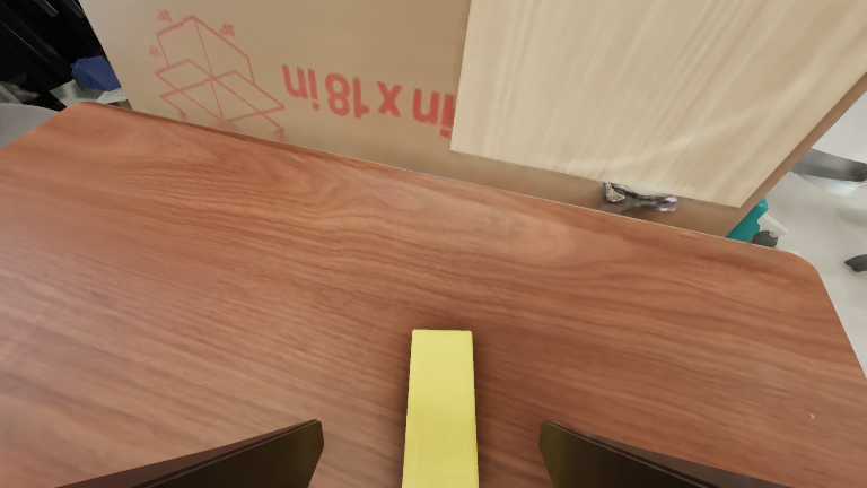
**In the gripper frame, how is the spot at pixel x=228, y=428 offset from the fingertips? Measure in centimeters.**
9.3 cm to the left, 2.8 cm down and 2.4 cm forward

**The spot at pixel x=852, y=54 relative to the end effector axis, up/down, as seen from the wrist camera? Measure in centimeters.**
14.4 cm up

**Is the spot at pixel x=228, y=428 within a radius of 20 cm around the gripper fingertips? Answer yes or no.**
yes

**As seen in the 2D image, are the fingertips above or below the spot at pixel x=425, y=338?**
below

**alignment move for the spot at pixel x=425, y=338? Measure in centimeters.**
0.3 cm to the left and 1.0 cm up

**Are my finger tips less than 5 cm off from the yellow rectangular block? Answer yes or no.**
yes

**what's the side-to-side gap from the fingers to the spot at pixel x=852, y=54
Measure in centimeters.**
21.9 cm to the right

